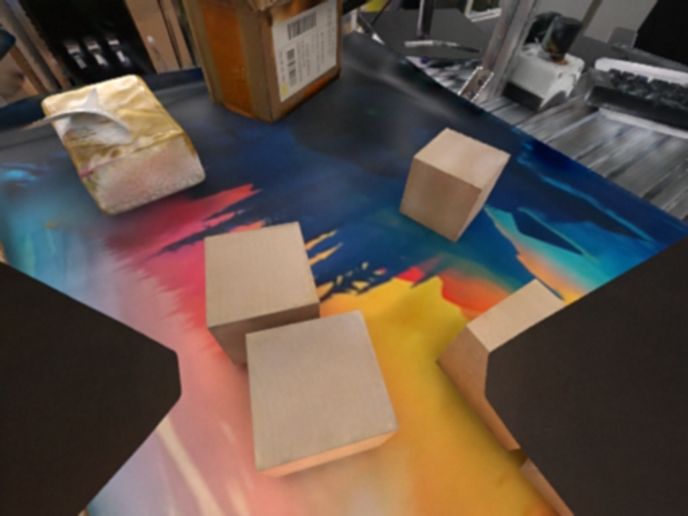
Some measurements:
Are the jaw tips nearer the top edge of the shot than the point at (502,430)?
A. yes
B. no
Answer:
A.
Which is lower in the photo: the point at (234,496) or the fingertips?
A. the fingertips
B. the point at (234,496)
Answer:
B.
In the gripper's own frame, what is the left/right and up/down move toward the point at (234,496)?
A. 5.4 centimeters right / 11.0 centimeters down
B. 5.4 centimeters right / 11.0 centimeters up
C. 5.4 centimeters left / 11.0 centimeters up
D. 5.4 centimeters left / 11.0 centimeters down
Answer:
D.
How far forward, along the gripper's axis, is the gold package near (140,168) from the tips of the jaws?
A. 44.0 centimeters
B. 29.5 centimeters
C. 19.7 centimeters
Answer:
C.
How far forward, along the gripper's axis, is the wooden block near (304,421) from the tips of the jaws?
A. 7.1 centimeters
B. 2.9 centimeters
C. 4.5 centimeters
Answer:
C.
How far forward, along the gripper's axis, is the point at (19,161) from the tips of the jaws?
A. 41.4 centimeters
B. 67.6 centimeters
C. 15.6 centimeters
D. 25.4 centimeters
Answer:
D.
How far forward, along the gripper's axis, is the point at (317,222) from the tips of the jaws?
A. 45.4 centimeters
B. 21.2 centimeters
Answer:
B.
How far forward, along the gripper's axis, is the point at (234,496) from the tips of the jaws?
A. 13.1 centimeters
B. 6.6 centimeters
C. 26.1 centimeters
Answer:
B.
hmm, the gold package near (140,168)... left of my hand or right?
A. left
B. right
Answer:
A.
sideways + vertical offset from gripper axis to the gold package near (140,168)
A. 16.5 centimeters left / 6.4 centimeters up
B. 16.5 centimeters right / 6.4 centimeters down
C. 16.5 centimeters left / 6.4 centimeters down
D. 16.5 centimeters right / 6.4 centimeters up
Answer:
A.
